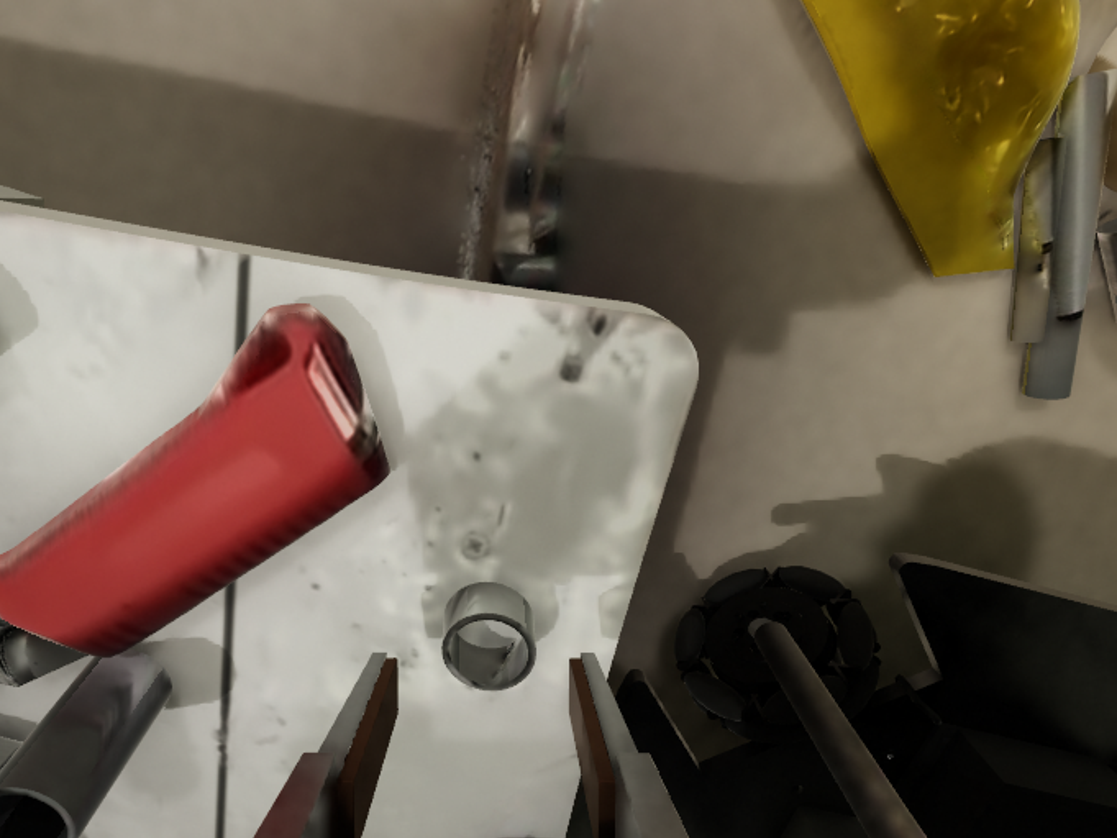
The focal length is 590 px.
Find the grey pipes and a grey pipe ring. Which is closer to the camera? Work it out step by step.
Grey pipes: pixel (1042, 304), depth ≈ 41.4 cm
Grey pipe ring: pixel (469, 666), depth ≈ 16.7 cm
Compare the depths: 16.7 < 41.4
Closer to the camera: grey pipe ring
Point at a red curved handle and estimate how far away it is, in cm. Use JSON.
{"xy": [253, 486], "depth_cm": 14.3}
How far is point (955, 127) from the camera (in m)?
0.37
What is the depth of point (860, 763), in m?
0.27
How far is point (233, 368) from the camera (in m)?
0.14
